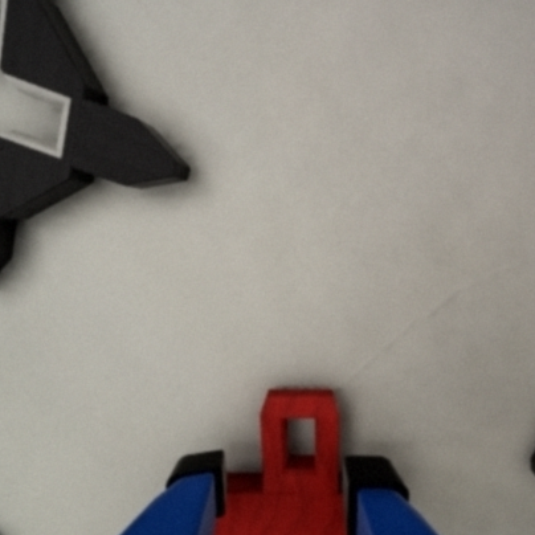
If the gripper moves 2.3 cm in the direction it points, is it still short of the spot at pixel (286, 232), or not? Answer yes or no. No
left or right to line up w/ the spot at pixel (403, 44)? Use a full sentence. To bring the tool in line with the spot at pixel (403, 44), nudge it right.
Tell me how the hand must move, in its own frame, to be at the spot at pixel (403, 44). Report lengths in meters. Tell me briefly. Move 0.025 m right, 0.099 m up and 0.009 m forward.
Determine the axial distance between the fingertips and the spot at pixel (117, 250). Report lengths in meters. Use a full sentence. The axial distance from the jaws to the spot at pixel (117, 250) is 0.011 m.
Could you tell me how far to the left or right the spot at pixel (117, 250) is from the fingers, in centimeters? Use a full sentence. In the left-right direction, the spot at pixel (117, 250) is displaced from the claw by 4.3 cm left.
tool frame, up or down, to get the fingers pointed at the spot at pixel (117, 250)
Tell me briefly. The gripper should go up.
